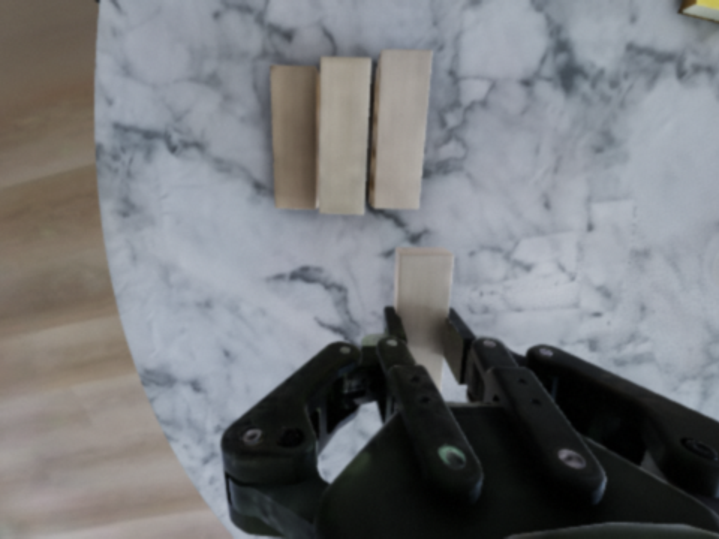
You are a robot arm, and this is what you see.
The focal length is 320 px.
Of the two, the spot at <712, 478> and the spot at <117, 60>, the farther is the spot at <117, 60>.
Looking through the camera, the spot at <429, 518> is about 6.2 centimetres away.
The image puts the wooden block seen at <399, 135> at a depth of 16.3 centimetres.
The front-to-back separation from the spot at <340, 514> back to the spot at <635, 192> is 14.7 centimetres.
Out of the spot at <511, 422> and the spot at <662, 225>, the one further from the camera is the spot at <662, 225>.
